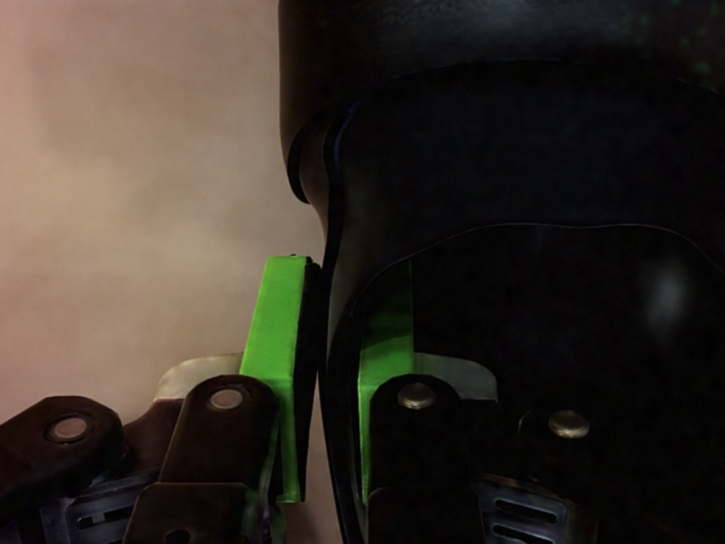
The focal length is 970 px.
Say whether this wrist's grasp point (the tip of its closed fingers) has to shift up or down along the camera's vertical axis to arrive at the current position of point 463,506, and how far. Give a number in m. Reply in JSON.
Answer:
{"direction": "down", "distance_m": 0.017}

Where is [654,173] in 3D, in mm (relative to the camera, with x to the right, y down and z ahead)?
(31, -10, 101)

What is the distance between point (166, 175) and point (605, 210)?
0.518 feet

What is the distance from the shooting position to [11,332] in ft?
0.872

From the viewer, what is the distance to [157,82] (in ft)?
0.744

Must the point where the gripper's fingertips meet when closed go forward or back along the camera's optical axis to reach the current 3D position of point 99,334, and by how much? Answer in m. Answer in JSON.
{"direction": "forward", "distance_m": 0.095}

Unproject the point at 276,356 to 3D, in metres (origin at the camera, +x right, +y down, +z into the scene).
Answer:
(-0.012, 0.012, 0.136)

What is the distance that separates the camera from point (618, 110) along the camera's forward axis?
102mm

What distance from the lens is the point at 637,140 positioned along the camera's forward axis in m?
0.101

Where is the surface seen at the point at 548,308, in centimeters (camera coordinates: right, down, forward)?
(3.6, 0.7, 18.8)

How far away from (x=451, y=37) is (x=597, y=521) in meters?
0.061

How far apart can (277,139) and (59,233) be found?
0.210 ft

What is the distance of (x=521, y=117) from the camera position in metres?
0.103

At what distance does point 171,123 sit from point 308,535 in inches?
5.19

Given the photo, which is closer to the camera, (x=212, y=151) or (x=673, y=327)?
(x=673, y=327)

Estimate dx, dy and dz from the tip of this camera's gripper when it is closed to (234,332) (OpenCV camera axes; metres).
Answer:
(-0.030, 0.009, 0.090)

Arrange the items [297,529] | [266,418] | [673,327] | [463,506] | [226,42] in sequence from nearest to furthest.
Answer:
[463,506]
[266,418]
[673,327]
[226,42]
[297,529]

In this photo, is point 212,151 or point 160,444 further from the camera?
point 212,151

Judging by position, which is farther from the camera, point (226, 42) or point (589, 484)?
point (226, 42)

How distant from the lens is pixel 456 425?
4.62 inches

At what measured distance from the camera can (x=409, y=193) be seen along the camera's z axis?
0.356 feet

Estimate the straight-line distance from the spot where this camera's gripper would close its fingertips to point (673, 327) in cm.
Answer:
6.3

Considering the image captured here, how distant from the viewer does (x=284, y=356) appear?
5.35 inches

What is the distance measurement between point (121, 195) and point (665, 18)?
6.50 inches

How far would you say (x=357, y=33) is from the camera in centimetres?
11.2

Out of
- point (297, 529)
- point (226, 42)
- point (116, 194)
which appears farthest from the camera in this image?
point (297, 529)

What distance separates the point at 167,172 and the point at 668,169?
0.159 meters
